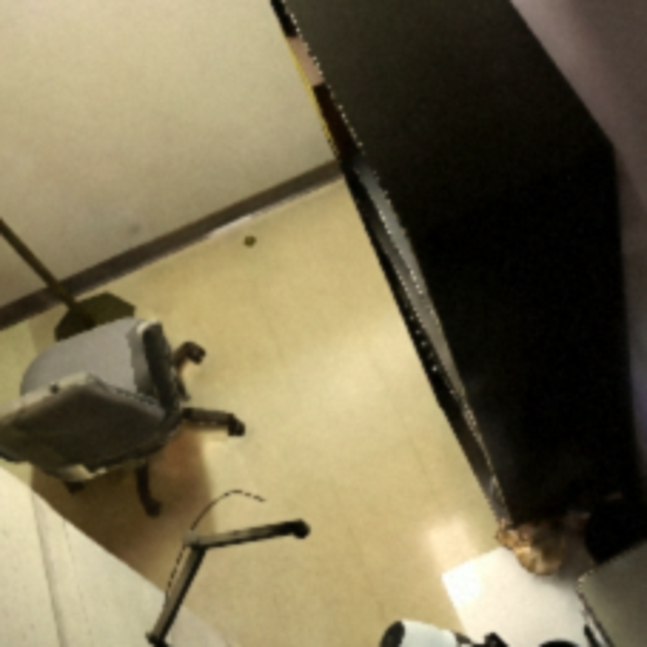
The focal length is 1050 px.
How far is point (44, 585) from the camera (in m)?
2.131
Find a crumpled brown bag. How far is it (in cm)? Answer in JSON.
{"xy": [523, 540], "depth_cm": 240.8}
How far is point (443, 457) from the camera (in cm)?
353.5
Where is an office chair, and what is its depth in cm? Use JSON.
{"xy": [112, 389], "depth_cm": 274.0}
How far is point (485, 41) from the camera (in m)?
1.633
